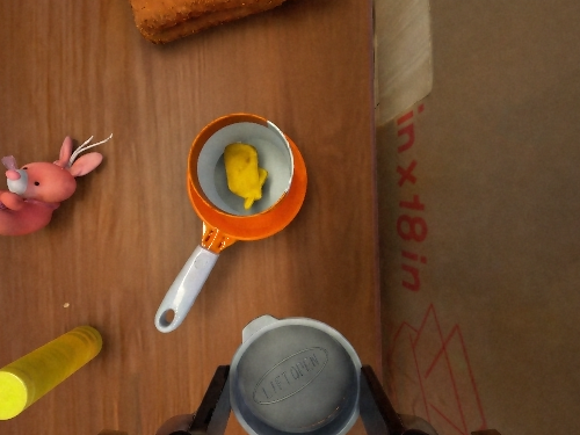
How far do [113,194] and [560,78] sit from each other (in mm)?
296

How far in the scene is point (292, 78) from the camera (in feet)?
0.68

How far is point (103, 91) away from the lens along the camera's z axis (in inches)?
7.93

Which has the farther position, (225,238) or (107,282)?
(107,282)

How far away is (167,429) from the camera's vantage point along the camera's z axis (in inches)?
3.31

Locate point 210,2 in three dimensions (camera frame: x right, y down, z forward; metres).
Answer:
(-0.060, -0.163, 0.179)

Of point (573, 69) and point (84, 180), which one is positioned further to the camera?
point (84, 180)

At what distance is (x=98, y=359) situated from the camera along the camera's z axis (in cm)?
20.3

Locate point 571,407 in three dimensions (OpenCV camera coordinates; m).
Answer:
(0.132, 0.089, 0.112)

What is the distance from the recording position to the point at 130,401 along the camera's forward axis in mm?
204

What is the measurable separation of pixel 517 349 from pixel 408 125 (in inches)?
6.80

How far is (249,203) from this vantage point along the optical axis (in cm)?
17.6

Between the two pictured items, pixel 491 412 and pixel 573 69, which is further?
pixel 491 412

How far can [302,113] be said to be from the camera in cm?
20.7

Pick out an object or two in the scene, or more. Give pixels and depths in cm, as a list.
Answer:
- yellow cylinder (14, 384): 14.2 cm
- pink plush toy (27, 205): 17.6 cm
- small yellow toy (240, 153): 18.1 cm
- metal container (280, 361): 12.1 cm

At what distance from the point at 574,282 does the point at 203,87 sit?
26.7cm

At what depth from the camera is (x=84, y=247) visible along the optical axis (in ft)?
0.66

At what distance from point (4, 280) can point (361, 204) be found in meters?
0.31
